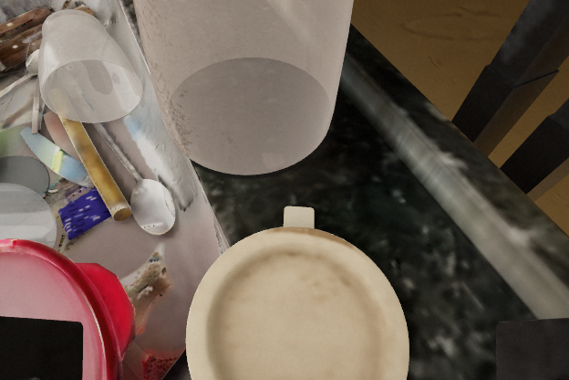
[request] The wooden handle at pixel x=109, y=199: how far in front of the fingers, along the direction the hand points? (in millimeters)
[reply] Roughly 208 millimeters.
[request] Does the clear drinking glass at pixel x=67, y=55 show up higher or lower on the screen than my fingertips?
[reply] The clear drinking glass at pixel x=67, y=55 is higher in the image.
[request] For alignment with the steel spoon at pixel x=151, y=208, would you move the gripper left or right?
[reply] Looks like left.
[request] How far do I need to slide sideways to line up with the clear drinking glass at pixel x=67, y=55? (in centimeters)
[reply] It's 17.6 centimeters to the left.
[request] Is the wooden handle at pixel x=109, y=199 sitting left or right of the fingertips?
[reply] Left!
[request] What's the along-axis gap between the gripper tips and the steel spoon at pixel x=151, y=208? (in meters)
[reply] Something like 0.219 meters.
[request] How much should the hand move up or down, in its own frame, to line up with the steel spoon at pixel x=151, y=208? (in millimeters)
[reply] Shift 24 millimeters up.
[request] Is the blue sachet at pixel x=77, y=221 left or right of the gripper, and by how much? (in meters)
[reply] Roughly 0.161 meters to the left.
